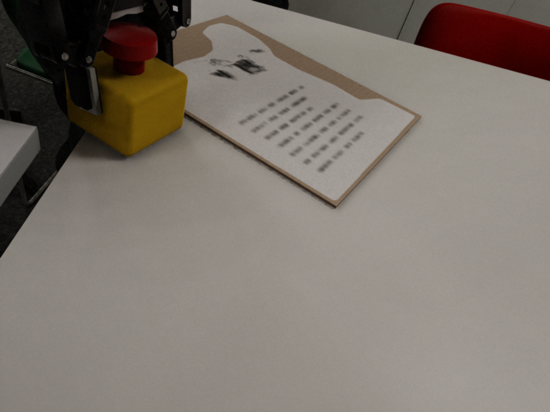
<question>Is the surface at (407, 212) or the cardboard sheet at (245, 95) the nearer one?</question>
<answer>surface at (407, 212)</answer>
<question>Depth comparison between the surface at (187, 13) and the surface at (305, 377): which is farther?</question>
<answer>surface at (187, 13)</answer>
<question>Distance of the surface at (512, 181) from the lens in cm? Just the number.</question>
<answer>48.0</answer>
<question>How far away does the surface at (544, 198) sit from the point where this was shot in cm? Just the number.</question>
<answer>47.1</answer>
<question>The cardboard sheet at (245, 95) and the surface at (187, 13): distance in cm? Just the number.</question>
<answer>11.2</answer>
<question>How far is the surface at (475, 208) from where the picture was taken in cm? Just the number.</question>
<answer>43.0</answer>
<question>Give me the depth of the surface at (541, 186). Use cm. Just the number.</question>
<answer>48.6</answer>
